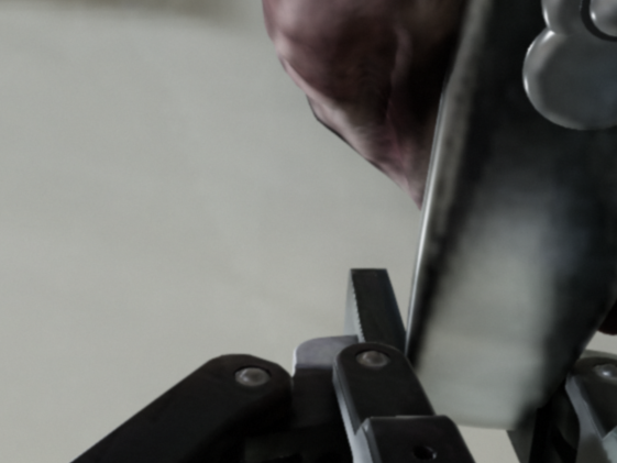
Along the viewing direction, how far away is the point at 332,77? In m, please. Return JSON.

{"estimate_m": 0.088}

Depth comparison between the point at 74,153 and the point at 426,120: which is farther? Return JSON.

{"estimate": "point at 74,153"}

distance from camera to the point at 124,73? In m, please. Return JSON.

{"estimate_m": 0.172}

Depth to the point at 303,223, please. In m, please. Return JSON.

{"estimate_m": 0.201}

What distance separates the point at 268,9 from the camera? In m, please. Return JSON.

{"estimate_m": 0.084}

how far away is the point at 332,77 from the point at 268,9
In m, please. Return JSON.

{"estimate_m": 0.010}

Tell me the distance between the camera and the point at 384,445. In m, please. Return JSON.

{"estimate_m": 0.098}

How long would a straight line from the point at 303,223 to the point at 124,73 be? In m, please. Return JSON.

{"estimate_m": 0.056}

